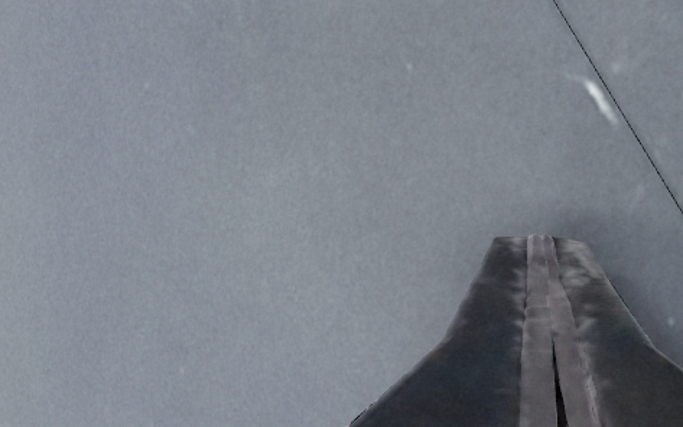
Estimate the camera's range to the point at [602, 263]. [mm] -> About 159 mm
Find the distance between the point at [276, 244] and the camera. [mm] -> About 205 mm
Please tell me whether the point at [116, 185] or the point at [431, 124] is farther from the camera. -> The point at [116, 185]
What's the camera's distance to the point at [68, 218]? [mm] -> About 249 mm
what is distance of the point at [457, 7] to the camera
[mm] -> About 178 mm
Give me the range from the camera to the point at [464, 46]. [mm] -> About 177 mm
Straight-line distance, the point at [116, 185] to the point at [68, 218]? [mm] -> About 17 mm
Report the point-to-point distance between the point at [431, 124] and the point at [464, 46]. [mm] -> About 12 mm
